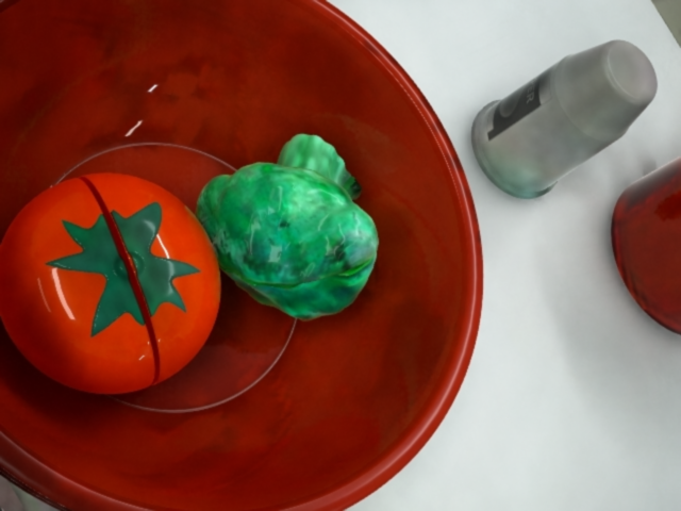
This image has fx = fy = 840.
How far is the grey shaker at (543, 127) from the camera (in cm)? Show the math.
Real span ~ 7.8 cm
Endpoints: (484, 173), (643, 53)
Span in the image = sqrt((643 - 484)**2 + (173 - 53)**2) = 199 px
Depth = focal length * real span / span in the image = 840 * 7.8 / 199 = 32.9 cm
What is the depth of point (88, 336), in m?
0.205
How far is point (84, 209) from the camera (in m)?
0.211
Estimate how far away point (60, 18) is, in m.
0.231
